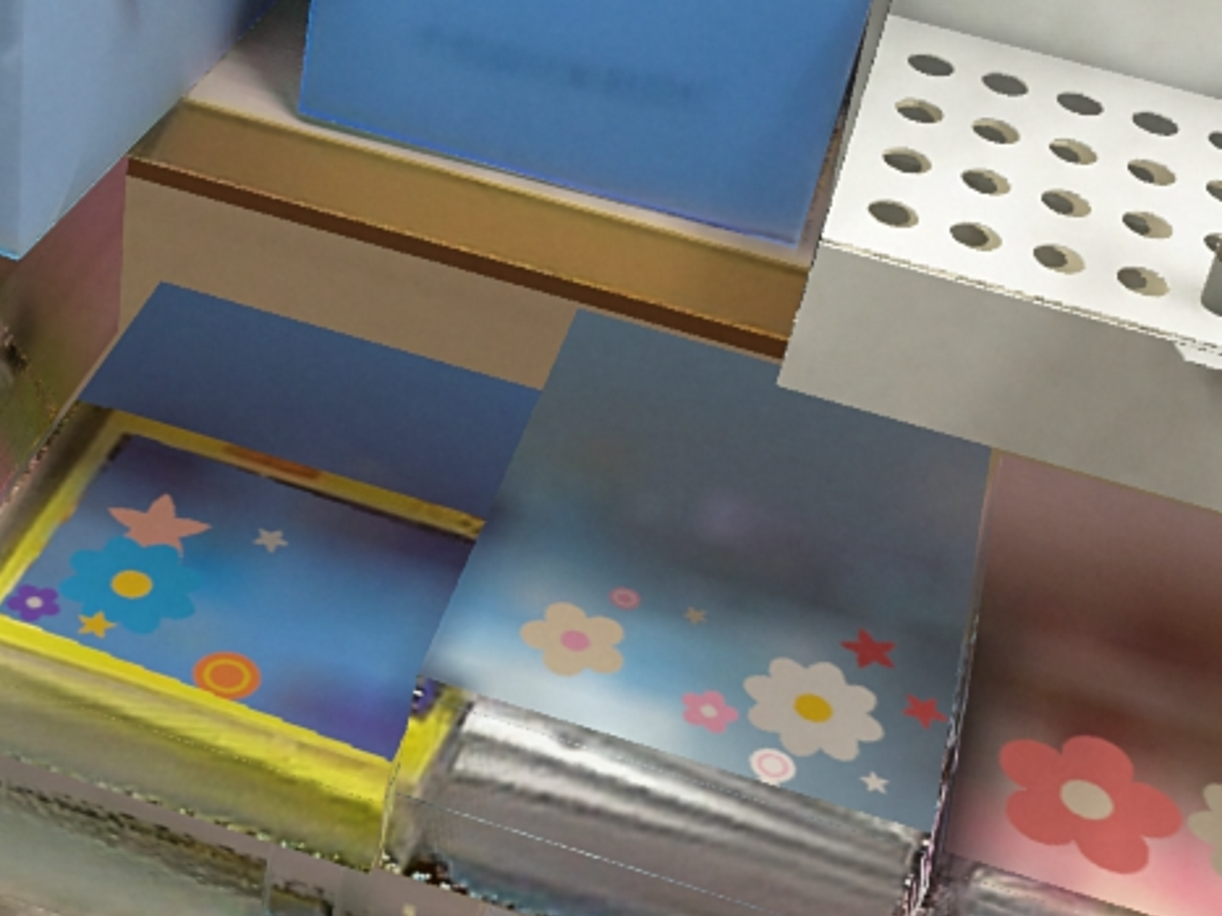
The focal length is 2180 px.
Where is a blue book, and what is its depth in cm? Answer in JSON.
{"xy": [699, 574], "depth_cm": 69.8}
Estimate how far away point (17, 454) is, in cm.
82.1
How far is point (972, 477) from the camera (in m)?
0.76
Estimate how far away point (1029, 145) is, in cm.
52.1
